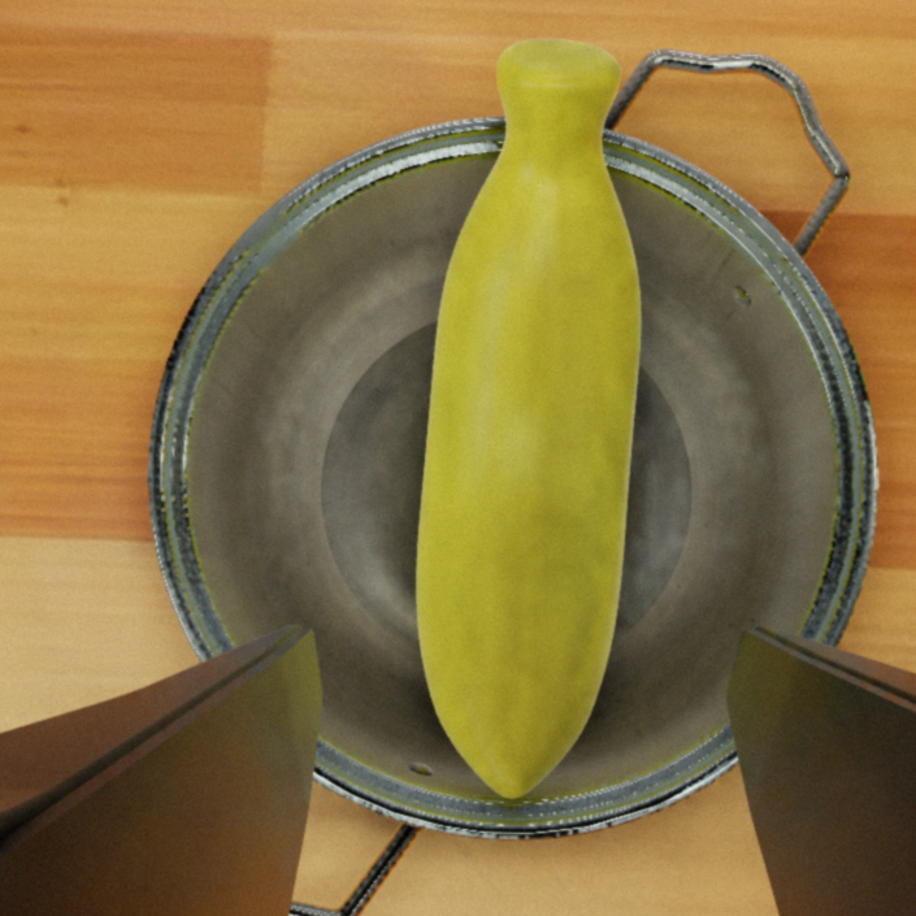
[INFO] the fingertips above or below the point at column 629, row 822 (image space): above
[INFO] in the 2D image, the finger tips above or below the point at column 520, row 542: below
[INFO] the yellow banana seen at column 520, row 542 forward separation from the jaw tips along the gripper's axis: 3.3 cm
